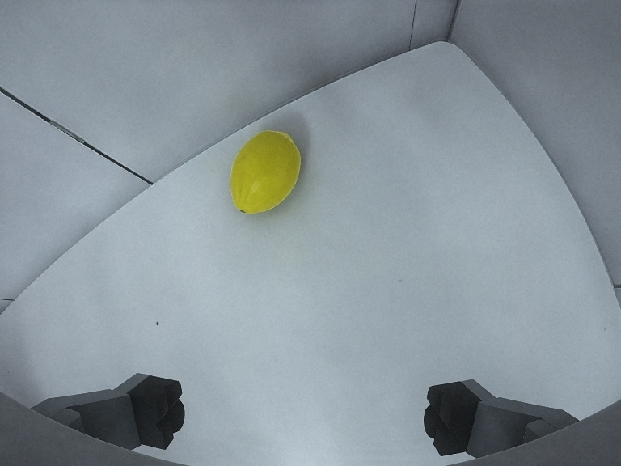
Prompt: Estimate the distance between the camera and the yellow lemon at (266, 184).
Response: The distance from the camera to the yellow lemon at (266, 184) is 0.260 m.

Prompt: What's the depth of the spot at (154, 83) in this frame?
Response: From where the picture was taken, the spot at (154, 83) is about 0.227 m away.

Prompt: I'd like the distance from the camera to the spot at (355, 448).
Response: The camera depth at the spot at (355, 448) is 0.252 m.

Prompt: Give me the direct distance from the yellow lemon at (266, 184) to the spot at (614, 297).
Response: The 3D distance between the yellow lemon at (266, 184) and the spot at (614, 297) comes to 0.435 m.

